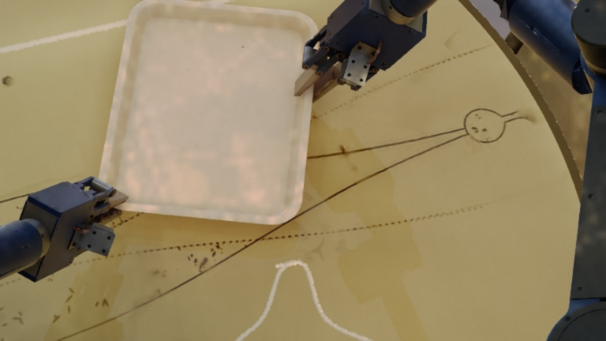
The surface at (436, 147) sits 189 cm from the camera.
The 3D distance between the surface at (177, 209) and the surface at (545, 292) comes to 42 cm.
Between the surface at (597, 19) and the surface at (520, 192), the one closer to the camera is the surface at (597, 19).
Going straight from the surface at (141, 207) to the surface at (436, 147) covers 36 cm.
